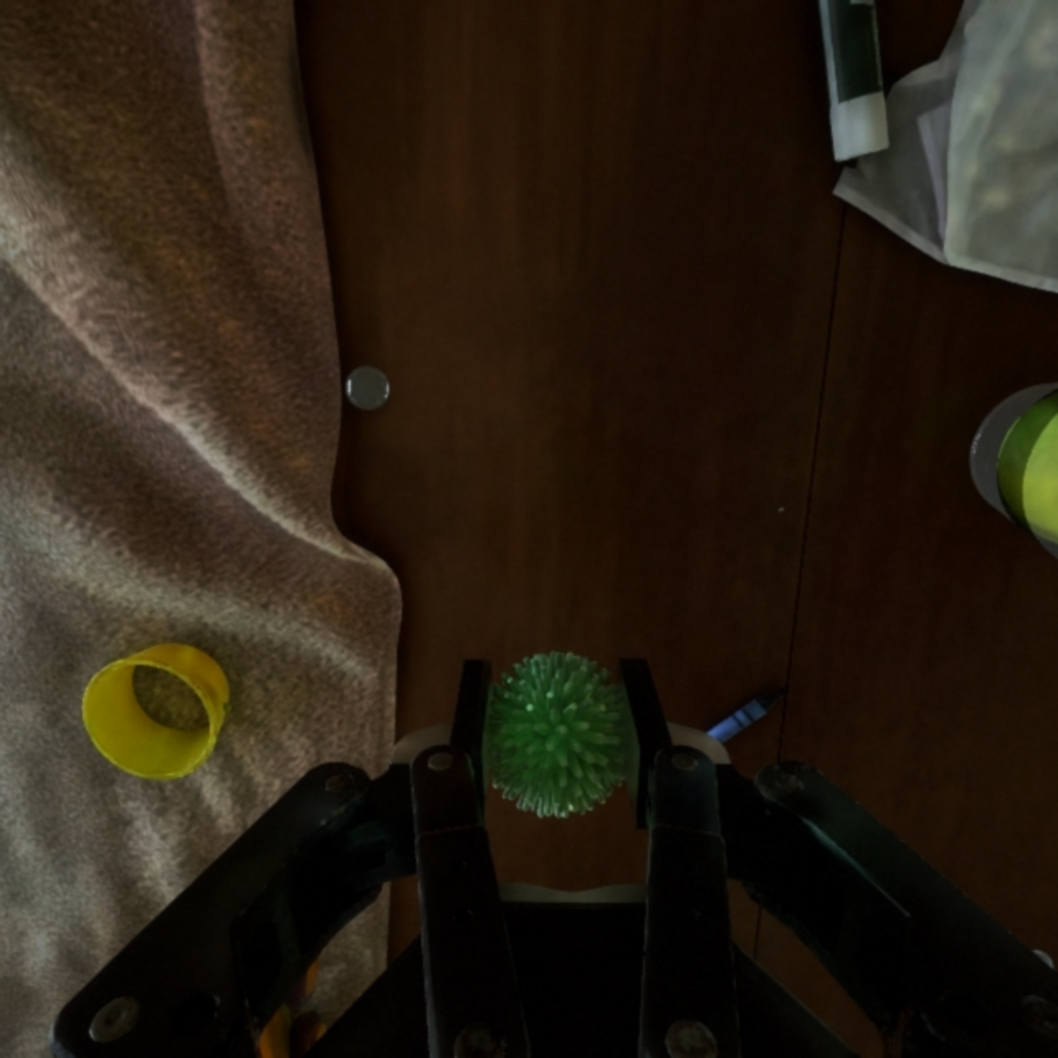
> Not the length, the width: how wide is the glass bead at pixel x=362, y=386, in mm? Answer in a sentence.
Width-wise, the glass bead at pixel x=362, y=386 comes in at 18 mm.
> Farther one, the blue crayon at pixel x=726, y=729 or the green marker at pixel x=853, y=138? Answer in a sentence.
Ranking the blue crayon at pixel x=726, y=729 and the green marker at pixel x=853, y=138 by depth, the farther comes out as the blue crayon.
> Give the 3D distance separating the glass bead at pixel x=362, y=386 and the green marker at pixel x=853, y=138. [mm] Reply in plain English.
Straight-line distance, the glass bead at pixel x=362, y=386 to the green marker at pixel x=853, y=138: 210 mm.
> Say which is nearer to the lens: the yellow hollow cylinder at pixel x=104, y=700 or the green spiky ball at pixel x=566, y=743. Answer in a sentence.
Between the yellow hollow cylinder at pixel x=104, y=700 and the green spiky ball at pixel x=566, y=743, the one more in the foreground is the green spiky ball.
